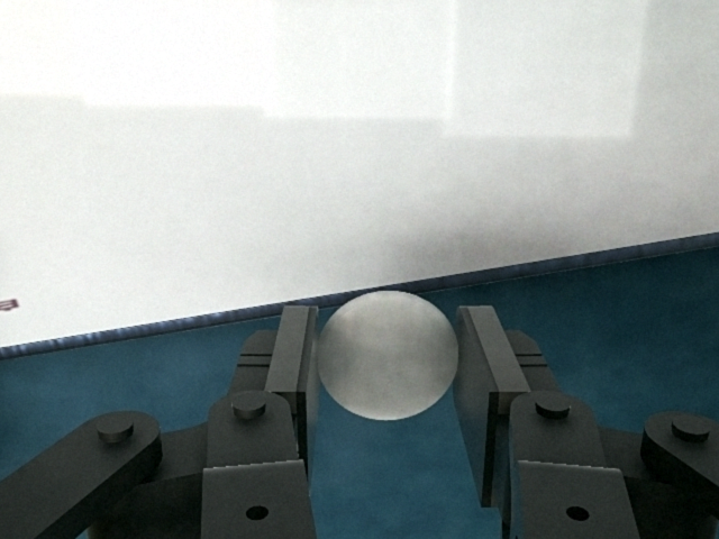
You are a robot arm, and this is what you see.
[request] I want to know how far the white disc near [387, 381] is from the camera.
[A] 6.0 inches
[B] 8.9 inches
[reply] A
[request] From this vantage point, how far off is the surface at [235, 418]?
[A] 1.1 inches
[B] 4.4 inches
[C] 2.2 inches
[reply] B
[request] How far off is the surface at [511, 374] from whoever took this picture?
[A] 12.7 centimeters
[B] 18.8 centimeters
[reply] A
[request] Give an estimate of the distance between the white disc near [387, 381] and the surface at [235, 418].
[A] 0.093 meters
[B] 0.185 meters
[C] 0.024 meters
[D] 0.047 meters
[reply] D
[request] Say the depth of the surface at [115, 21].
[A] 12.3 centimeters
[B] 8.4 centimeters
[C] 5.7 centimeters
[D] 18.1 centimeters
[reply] D
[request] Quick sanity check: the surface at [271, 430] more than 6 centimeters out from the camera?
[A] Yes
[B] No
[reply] A
